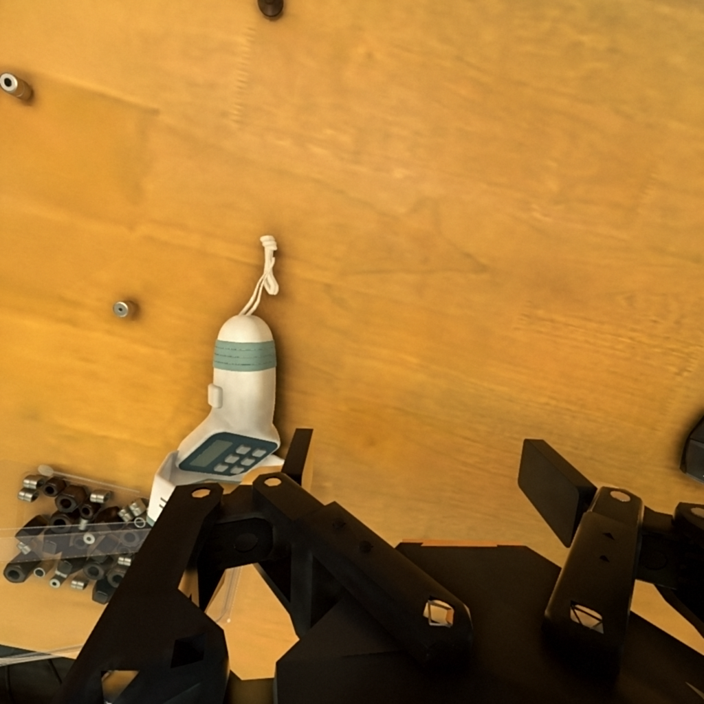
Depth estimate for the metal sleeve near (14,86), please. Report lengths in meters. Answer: Approx. 0.224 m
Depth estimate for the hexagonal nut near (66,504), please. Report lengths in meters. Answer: Approx. 0.288 m
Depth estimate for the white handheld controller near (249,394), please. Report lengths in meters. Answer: Approx. 0.238 m
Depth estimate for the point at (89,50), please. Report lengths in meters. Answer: Approx. 0.231 m
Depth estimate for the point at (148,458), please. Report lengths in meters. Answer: Approx. 0.292 m
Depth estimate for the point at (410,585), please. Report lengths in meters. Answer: Approx. 0.070 m
